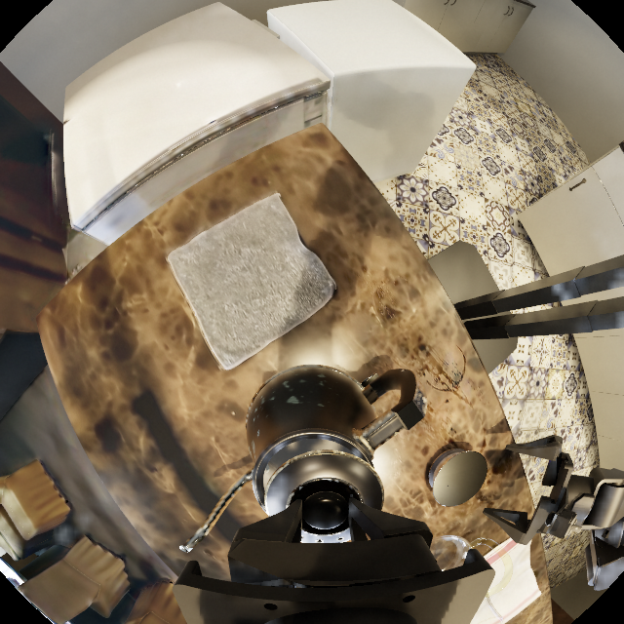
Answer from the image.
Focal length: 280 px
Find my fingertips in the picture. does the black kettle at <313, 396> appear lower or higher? Higher.
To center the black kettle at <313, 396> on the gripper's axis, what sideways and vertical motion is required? 0.7 centimetres left / 5.5 centimetres up.
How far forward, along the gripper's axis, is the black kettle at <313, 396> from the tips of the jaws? 9.7 centimetres.
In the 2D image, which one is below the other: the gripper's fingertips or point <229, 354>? The gripper's fingertips.
